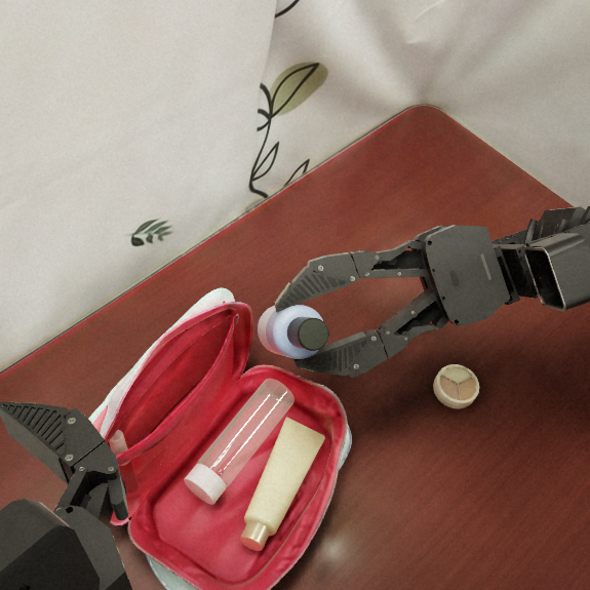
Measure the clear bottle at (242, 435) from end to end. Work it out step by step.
True size ≈ 10.8 cm
Opposite edges: (214, 472), (283, 384)
Size in pixels = √((283 − 214)² + (472 − 384)²) = 112 px
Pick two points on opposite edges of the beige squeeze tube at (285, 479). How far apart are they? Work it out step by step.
True size ≈ 3.6 cm
Opposite edges: (264, 469), (299, 486)
Size in pixels = √((299 − 264)² + (486 − 469)²) = 39 px
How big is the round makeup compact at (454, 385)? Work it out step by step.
True size ≈ 4.5 cm
Opposite edges: (436, 376), (476, 396)
Size in pixels = √((476 − 436)² + (396 − 376)²) = 45 px
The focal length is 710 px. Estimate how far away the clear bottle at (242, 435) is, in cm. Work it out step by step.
Depth = focal length × true size ÷ size in pixels = 710 × 10.8 ÷ 112 = 68.5 cm
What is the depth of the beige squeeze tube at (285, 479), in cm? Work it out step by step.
Depth = focal length × true size ÷ size in pixels = 710 × 3.6 ÷ 39 = 65.5 cm
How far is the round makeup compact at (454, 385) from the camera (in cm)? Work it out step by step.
Depth = focal length × true size ÷ size in pixels = 710 × 4.5 ÷ 45 = 71.0 cm
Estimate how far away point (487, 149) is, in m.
0.946
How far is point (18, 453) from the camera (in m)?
0.671
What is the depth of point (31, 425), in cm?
41.2
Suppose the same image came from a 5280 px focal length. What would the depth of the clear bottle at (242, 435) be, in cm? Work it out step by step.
Depth = focal length × true size ÷ size in pixels = 5280 × 10.8 ÷ 112 = 509.1 cm
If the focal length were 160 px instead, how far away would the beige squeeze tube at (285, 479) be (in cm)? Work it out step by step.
Depth = focal length × true size ÷ size in pixels = 160 × 3.6 ÷ 39 = 14.8 cm
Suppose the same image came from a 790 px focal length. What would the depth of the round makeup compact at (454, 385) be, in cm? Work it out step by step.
Depth = focal length × true size ÷ size in pixels = 790 × 4.5 ÷ 45 = 79.0 cm
